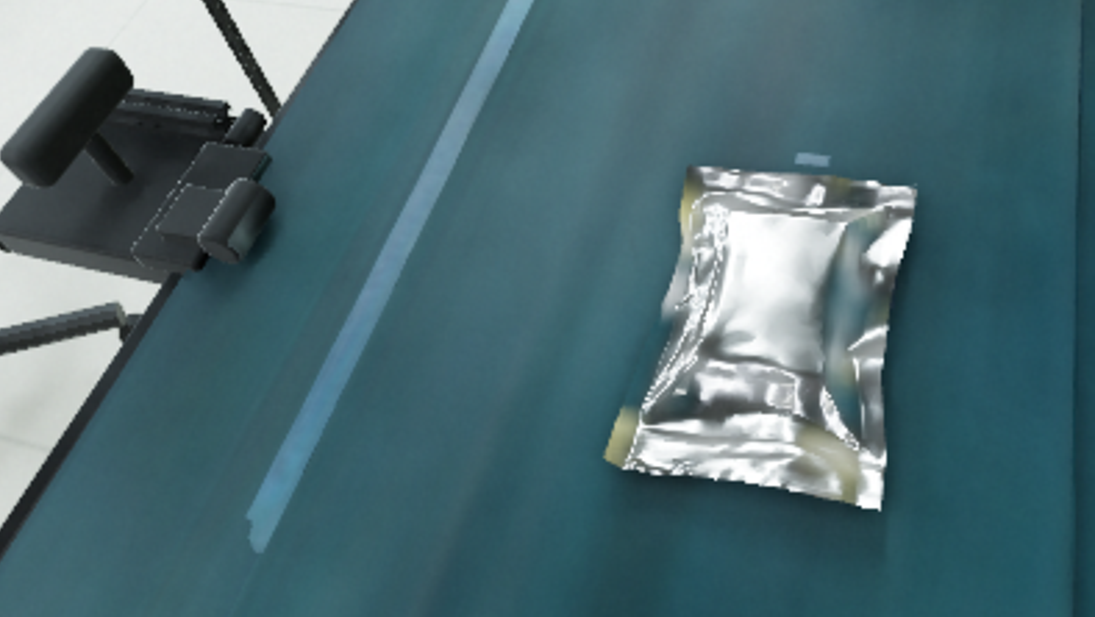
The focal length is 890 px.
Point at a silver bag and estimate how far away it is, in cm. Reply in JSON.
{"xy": [782, 390], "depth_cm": 40.4}
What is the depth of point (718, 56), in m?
0.546
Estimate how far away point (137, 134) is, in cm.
58.3
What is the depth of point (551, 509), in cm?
40.1
